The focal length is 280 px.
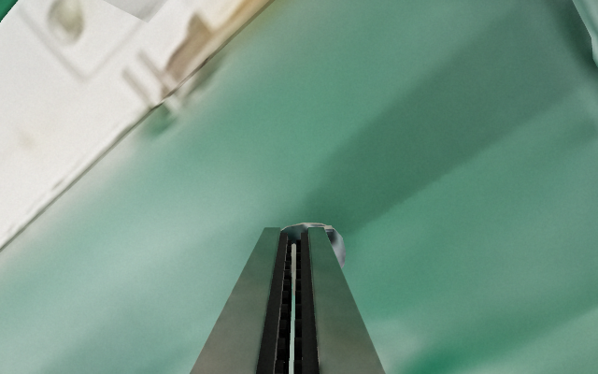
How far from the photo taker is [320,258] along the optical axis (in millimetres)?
59

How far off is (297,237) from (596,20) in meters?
0.101

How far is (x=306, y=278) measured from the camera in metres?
0.053

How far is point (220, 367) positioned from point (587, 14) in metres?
0.120

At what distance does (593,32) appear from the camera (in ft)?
0.264

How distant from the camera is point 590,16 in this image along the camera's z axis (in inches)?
3.03

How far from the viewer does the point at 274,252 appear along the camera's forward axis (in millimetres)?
61

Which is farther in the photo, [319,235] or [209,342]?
[319,235]

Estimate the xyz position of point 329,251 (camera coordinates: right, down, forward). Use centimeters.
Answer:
(0.7, 1.4, 6.2)

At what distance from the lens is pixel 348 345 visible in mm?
36

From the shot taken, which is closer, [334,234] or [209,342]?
[209,342]

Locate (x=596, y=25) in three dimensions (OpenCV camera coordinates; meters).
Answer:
(0.081, -0.044, 0.077)

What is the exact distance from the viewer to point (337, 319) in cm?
4.0

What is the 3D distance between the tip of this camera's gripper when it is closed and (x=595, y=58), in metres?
0.106

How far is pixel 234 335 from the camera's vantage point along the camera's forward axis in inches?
1.47

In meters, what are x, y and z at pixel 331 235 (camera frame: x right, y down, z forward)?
(0.010, 0.015, 0.086)

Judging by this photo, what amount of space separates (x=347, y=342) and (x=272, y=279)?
0.79 inches

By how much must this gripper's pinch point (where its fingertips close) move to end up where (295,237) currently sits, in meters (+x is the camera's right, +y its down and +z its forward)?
(0.000, -0.007, 0.010)

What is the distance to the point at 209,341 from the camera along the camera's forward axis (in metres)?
0.036

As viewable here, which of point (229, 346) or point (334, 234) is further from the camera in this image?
point (334, 234)
